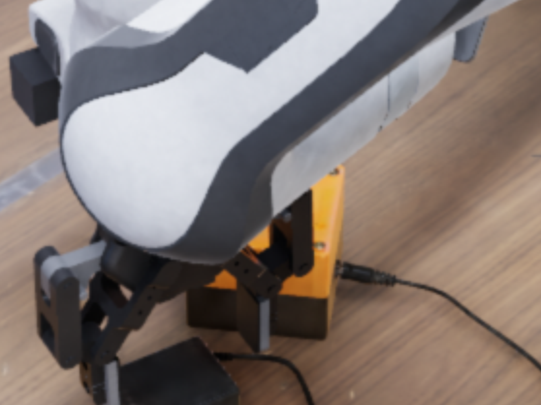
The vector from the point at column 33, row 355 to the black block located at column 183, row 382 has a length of 0.10 m.
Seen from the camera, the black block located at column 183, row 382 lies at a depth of 1.30 m.
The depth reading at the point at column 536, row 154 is 1.47 m.
